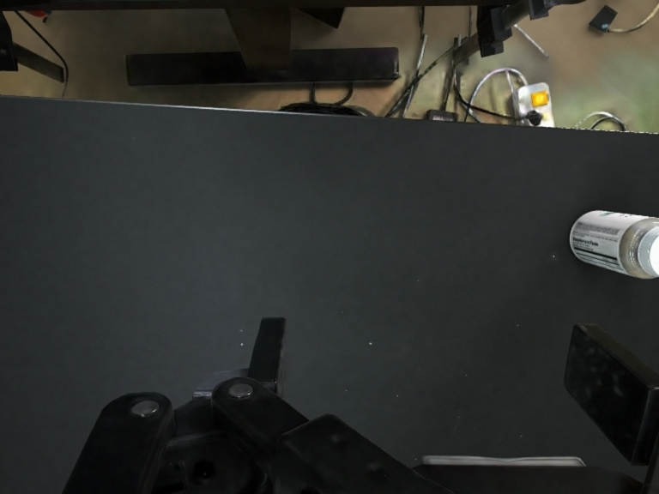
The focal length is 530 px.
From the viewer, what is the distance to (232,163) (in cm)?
46.5

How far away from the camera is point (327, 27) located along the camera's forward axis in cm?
115.7

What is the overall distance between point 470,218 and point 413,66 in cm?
79.4

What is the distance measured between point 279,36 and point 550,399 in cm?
66.7

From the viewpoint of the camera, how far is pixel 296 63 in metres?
1.134

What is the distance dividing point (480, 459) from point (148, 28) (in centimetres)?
122.5

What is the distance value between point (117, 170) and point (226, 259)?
12.2cm

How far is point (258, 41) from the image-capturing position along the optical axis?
0.881m

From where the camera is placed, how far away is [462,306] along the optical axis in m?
0.499

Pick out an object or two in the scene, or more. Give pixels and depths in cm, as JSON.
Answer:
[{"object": "white bottle", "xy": [603, 242], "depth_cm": 44.1}]

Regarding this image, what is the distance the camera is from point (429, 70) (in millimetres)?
1187

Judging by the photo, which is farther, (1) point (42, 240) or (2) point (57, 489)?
(2) point (57, 489)

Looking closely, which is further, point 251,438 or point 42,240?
point 42,240

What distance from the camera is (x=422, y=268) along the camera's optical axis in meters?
0.491

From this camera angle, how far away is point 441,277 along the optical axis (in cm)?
49.4

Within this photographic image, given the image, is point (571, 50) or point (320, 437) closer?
point (320, 437)

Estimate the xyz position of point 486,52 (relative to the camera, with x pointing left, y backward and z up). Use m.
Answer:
(-0.167, -0.561, 0.207)

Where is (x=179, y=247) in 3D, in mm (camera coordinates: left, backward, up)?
(134, -472, 0)
